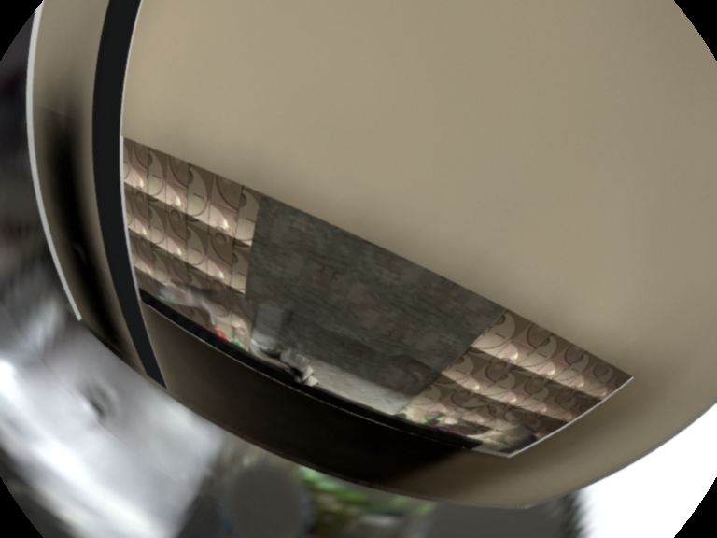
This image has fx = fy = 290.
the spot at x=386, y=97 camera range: 44.1 centimetres
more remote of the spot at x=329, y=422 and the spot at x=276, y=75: The spot at x=329, y=422
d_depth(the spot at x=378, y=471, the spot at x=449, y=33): 105.2 centimetres
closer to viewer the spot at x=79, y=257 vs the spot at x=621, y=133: The spot at x=621, y=133
